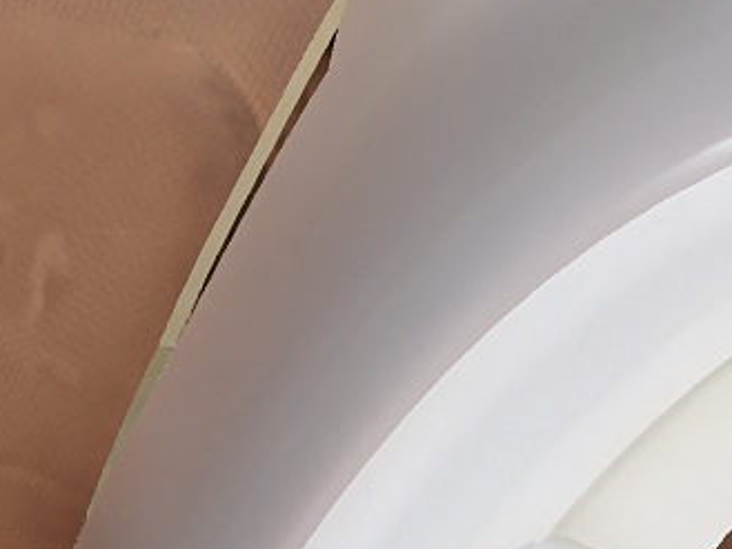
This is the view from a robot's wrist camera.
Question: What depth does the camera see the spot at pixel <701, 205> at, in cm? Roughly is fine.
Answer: 13 centimeters

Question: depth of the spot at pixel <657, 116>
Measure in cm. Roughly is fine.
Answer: 13 centimeters

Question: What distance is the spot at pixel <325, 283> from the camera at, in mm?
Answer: 155 millimeters

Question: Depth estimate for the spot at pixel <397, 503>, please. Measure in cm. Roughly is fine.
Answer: 14 centimeters

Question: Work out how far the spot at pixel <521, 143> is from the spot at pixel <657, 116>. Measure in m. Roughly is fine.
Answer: 0.01 meters

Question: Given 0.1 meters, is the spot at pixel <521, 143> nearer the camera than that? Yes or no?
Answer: no

